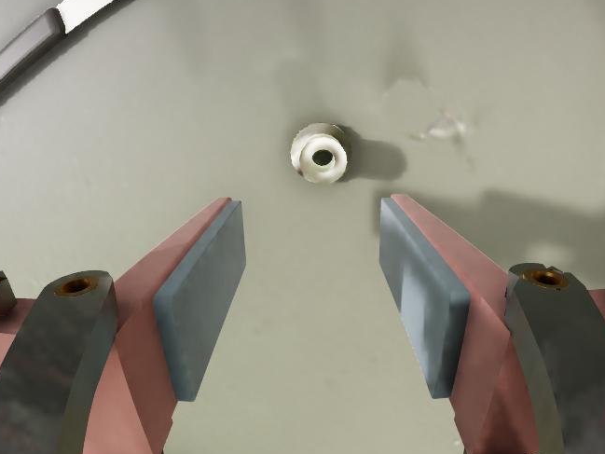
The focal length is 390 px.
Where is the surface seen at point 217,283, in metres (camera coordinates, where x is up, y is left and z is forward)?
(-0.011, 0.017, 0.078)

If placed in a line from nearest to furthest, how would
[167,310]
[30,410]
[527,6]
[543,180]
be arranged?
[30,410] → [167,310] → [527,6] → [543,180]

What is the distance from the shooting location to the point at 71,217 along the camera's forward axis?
0.167 metres

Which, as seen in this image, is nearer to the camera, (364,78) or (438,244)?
(438,244)

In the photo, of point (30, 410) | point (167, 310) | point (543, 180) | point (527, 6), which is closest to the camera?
point (30, 410)

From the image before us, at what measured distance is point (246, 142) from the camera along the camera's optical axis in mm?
157

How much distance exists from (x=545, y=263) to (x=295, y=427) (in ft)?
0.530

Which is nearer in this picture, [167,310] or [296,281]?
[167,310]

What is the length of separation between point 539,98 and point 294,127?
10.9 cm

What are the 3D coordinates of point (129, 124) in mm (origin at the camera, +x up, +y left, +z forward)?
(45, 74, 155)

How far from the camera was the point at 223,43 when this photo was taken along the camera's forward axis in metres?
0.145

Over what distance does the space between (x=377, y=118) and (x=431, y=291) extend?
4.23 inches

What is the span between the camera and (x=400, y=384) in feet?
0.628

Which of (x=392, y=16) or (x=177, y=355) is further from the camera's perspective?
(x=392, y=16)

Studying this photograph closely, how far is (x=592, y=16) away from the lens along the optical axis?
0.433 feet

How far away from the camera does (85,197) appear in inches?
6.47

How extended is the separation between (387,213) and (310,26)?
8.9 cm

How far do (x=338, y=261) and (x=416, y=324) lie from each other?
10.3 centimetres

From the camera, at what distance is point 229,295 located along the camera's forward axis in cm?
8.9

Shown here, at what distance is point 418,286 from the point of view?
68mm

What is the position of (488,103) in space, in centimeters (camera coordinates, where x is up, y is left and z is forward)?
(5.3, -7.8, 14.9)

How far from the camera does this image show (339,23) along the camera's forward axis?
0.464 feet

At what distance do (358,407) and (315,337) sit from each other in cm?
5.3
